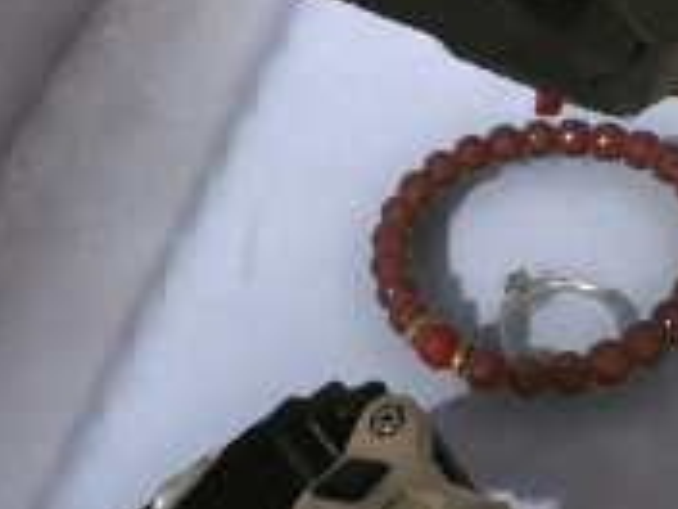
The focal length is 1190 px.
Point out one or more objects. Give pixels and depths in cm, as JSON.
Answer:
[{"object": "silver ring", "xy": [525, 283], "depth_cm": 20.9}, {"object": "red bead bracelet", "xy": [414, 314], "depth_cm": 20.3}]

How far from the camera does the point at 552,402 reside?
0.653 feet

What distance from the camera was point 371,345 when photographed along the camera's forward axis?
0.21 meters

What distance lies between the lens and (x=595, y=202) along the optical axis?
0.22 metres

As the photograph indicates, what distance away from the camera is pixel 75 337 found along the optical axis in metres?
0.23

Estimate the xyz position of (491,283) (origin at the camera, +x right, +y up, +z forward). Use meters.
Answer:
(0.027, -0.005, 0.217)

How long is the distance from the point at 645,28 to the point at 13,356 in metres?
0.17

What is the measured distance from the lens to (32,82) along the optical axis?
27.7 cm

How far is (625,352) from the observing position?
189 millimetres

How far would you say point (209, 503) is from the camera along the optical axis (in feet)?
0.57

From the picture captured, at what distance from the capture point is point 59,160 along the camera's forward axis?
10.39 inches

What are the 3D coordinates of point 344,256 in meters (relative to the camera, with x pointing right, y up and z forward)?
(0.001, 0.000, 0.228)
